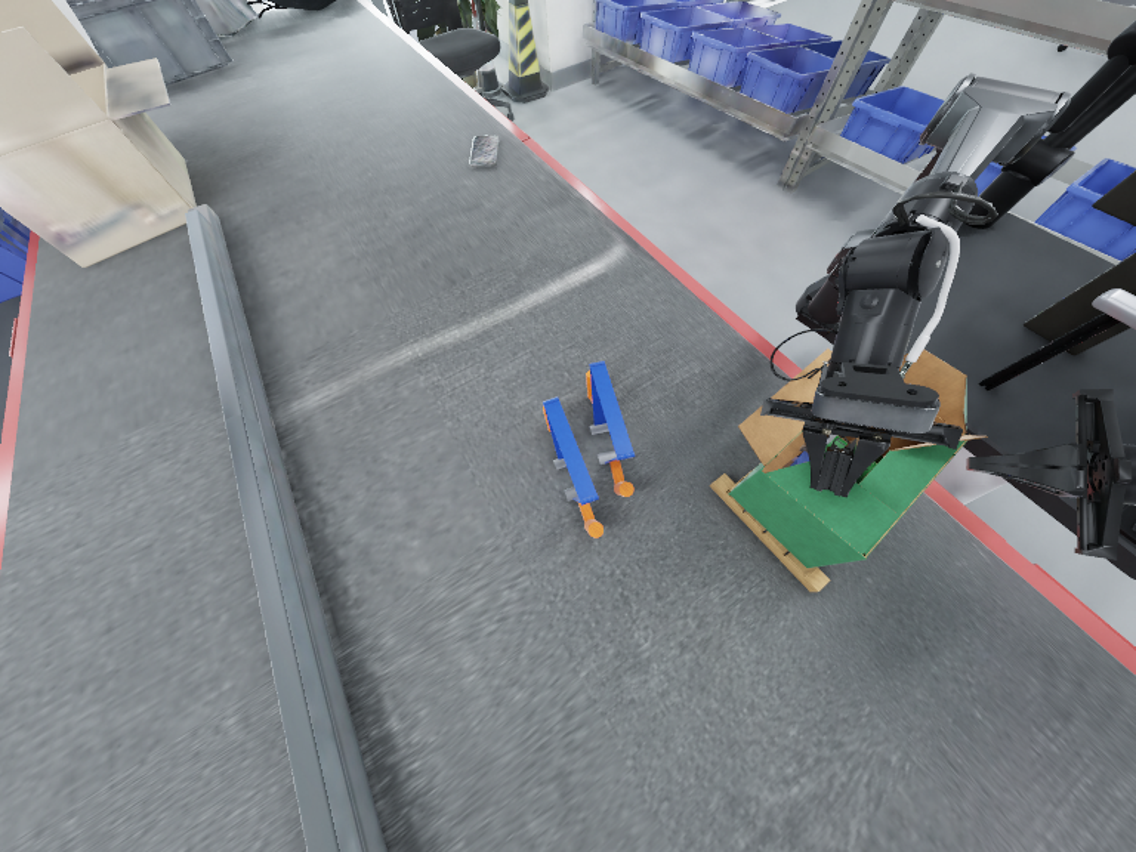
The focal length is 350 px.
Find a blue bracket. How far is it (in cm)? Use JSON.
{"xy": [596, 376], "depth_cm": 53.8}
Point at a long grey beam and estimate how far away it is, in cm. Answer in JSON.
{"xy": [336, 694], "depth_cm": 46.5}
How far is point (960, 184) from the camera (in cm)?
30.9
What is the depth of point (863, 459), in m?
0.358
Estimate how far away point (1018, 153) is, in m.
0.372
